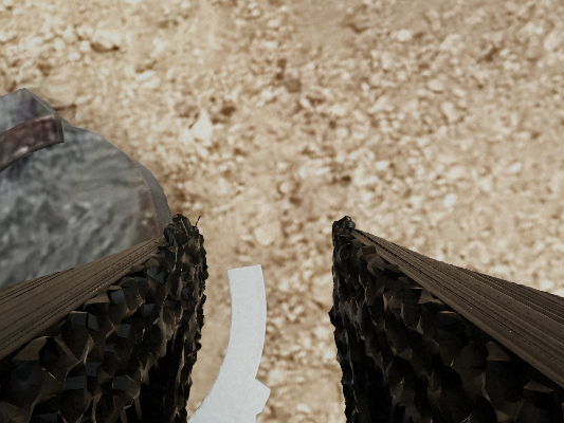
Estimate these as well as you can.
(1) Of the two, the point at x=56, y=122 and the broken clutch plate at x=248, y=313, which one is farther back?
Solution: The point at x=56, y=122
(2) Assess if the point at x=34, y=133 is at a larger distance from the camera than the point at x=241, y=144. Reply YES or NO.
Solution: NO
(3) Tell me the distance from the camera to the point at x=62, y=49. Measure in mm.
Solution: 173 mm
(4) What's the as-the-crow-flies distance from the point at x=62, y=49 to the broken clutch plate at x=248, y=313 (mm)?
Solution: 119 mm
